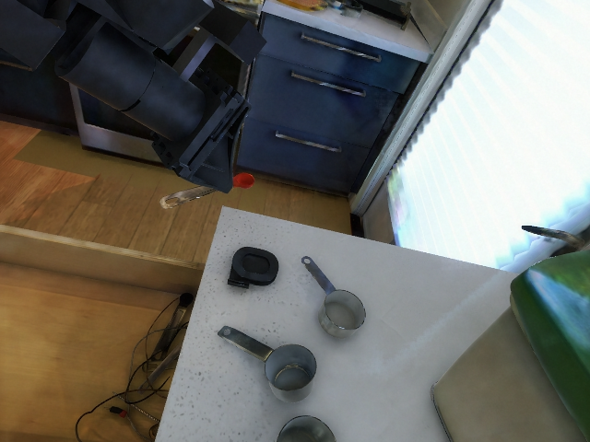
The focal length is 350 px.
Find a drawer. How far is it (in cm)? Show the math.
Location: (321, 46)
Opposite edges: (262, 33), (412, 75)
Span in pixels = √((412 - 262)² + (75 - 33)²) = 156 px
Physical span ≈ 64.9 cm
Depth = focal length × physical span / span in pixels = 350 × 64.9 / 156 = 145.6 cm
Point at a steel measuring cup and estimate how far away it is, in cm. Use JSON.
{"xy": [281, 368], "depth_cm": 39.9}
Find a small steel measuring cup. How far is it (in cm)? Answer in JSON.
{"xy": [344, 308], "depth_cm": 47.8}
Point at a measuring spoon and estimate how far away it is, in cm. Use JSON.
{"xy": [188, 195], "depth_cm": 40.5}
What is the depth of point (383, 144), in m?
1.743
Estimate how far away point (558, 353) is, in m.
0.257
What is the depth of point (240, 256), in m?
0.473
